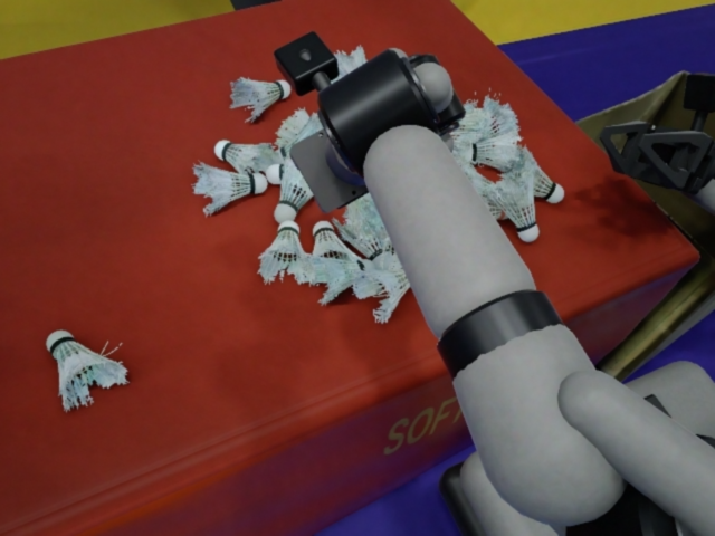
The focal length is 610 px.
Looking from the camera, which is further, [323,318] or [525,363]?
[323,318]

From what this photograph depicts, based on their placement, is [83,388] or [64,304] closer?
[83,388]

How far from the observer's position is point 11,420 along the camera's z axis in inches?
23.06

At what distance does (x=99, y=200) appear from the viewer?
75.2 cm

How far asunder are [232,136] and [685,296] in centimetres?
73.7

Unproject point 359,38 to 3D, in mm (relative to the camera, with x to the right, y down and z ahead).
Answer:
(3, -383, 1011)

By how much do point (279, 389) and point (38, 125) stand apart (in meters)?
0.50

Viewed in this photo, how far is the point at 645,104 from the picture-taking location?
113.1 centimetres

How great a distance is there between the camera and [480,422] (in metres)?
0.29

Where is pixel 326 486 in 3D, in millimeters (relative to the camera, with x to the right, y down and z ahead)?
(-40, 287, 797)

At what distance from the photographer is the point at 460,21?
1.08 meters

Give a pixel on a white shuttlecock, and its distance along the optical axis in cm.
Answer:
(69, 363), 58.3 cm

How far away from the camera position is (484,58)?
102.0 centimetres

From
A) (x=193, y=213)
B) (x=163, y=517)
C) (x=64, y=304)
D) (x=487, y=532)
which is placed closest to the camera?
(x=163, y=517)

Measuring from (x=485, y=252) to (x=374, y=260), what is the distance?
1.375 ft

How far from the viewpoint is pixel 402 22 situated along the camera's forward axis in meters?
1.05

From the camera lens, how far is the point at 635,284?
78.6 cm

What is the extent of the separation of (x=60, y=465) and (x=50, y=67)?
595 millimetres
